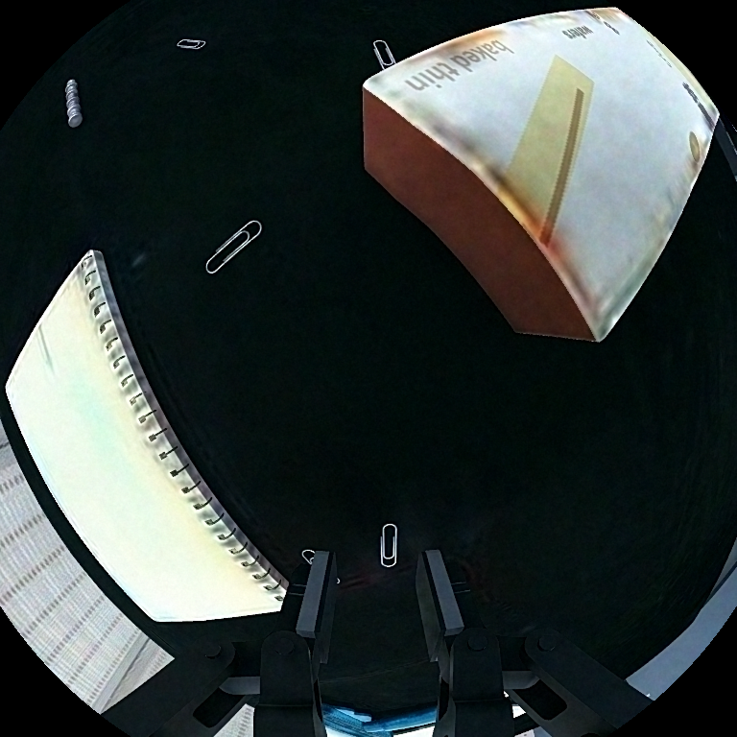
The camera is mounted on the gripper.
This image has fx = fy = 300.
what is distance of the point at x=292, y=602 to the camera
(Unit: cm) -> 7.1 cm
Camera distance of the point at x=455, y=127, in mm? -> 52 mm
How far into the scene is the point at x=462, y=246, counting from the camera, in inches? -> 3.6 in
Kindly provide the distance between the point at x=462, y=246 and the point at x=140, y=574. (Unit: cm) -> 25.0 cm
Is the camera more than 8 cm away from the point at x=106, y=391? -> yes
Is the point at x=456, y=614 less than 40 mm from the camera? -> no
